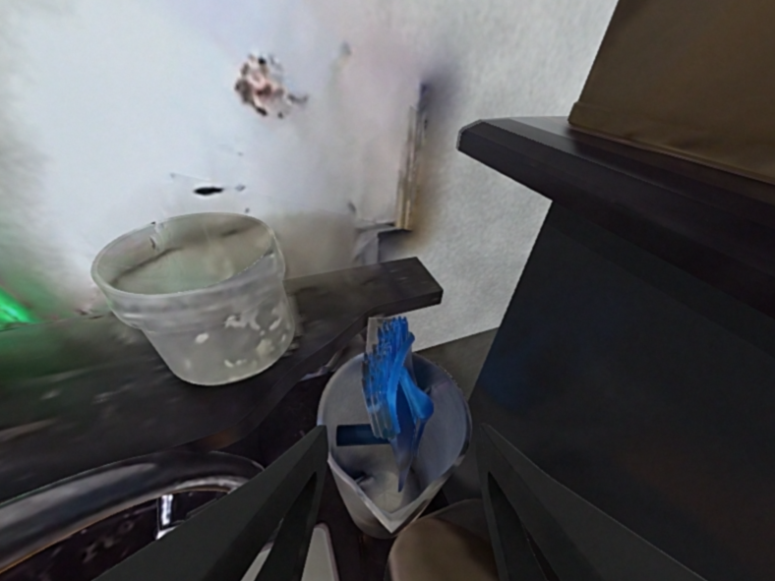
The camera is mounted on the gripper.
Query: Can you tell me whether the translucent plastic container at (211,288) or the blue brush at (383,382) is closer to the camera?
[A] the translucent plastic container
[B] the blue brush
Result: B
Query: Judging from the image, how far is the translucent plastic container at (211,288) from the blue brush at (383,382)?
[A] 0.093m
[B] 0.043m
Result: A
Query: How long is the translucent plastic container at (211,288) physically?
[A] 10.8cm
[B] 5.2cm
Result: A
